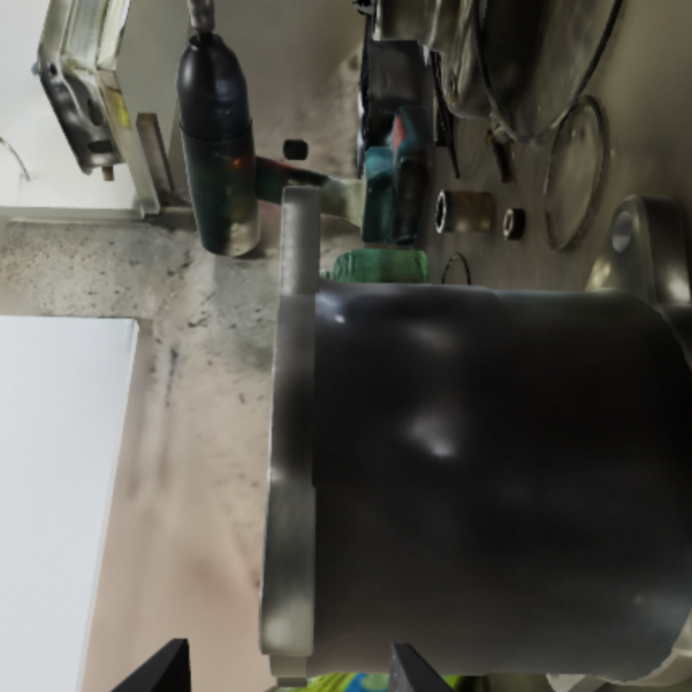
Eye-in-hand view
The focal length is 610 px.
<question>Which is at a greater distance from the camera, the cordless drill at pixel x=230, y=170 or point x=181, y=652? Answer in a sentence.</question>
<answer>It's the cordless drill at pixel x=230, y=170.</answer>
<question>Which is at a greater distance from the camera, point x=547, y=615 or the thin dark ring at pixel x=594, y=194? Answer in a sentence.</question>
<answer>It's the thin dark ring at pixel x=594, y=194.</answer>
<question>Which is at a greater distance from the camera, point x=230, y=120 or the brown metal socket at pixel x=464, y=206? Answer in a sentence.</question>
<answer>It's point x=230, y=120.</answer>
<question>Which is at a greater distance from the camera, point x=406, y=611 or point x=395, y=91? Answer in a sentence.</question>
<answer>It's point x=395, y=91.</answer>
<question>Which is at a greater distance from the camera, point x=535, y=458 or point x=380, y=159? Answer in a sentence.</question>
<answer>It's point x=380, y=159.</answer>
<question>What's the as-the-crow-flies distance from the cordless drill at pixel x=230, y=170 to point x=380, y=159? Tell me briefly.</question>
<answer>About 0.13 metres apart.</answer>
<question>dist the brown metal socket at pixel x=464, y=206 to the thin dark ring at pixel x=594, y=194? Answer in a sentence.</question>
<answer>My estimate is 0.13 metres.</answer>
